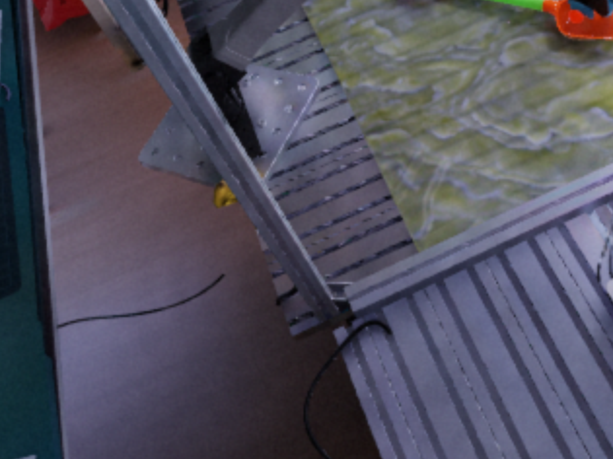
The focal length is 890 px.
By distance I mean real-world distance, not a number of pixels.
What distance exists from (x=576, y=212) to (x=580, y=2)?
34.3 cm

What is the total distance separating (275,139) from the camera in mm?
1353

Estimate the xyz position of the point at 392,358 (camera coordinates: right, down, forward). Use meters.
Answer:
(0.104, 0.155, 1.078)

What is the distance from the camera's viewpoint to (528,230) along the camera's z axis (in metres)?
1.09

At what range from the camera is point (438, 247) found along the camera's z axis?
111.1cm

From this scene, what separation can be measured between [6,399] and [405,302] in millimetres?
575

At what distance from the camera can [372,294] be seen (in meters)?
1.11

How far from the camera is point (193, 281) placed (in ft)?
7.24

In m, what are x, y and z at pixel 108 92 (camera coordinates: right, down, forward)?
(-0.575, -0.402, 2.628)

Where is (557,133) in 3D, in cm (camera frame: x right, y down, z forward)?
(35.6, -13.6, 122.9)

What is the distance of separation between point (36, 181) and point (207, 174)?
12.68 inches

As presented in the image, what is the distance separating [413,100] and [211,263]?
1007 mm

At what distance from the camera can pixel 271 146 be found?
1347 mm

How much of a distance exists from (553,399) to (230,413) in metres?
1.12

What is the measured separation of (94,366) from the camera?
2165 mm

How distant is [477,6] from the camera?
1392 mm

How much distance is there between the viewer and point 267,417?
1.97 meters
